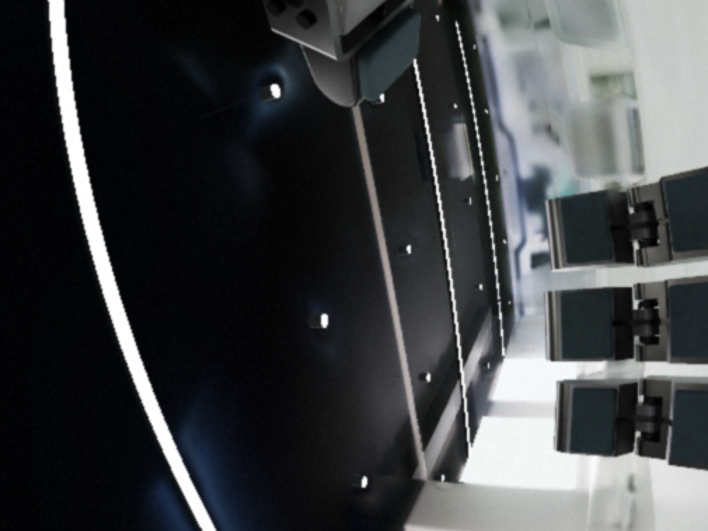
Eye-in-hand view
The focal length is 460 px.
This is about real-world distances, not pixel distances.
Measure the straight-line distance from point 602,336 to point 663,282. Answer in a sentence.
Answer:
I'd say 2.8 centimeters.
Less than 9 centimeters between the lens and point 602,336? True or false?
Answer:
False
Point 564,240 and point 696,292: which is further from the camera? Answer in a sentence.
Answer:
The farther one is point 564,240.
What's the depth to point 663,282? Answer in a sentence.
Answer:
Its depth is about 12.5 centimeters.
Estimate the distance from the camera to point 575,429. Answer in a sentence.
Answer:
Point 575,429 sits about 13.1 centimeters away.
